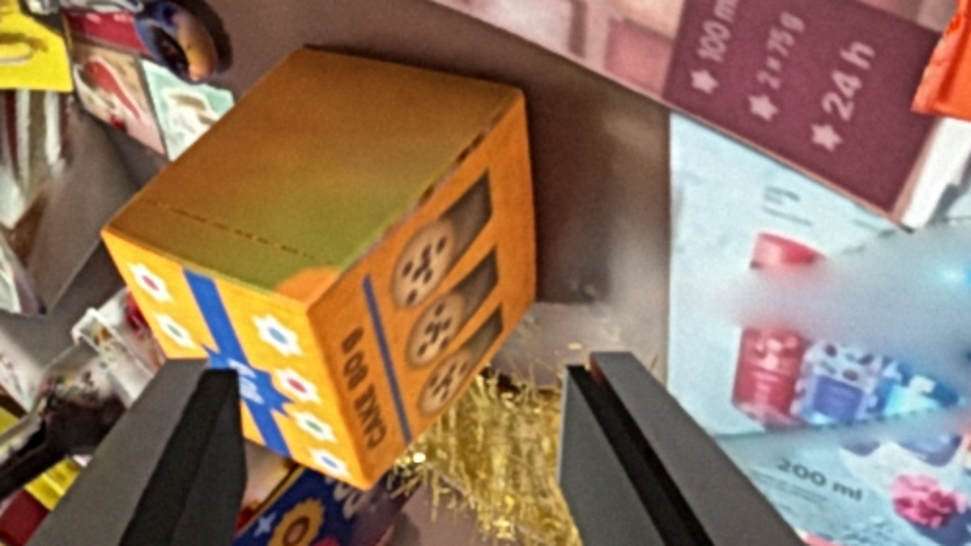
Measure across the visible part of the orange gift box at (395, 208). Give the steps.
True size: about 12.6 cm
Edges: (260, 79), (516, 324)
Size in pixels = sqrt((516 - 260)^2 + (324 - 79)^2) = 354 px
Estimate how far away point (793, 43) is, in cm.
19.3
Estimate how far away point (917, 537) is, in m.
0.293
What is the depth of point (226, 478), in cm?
7.2
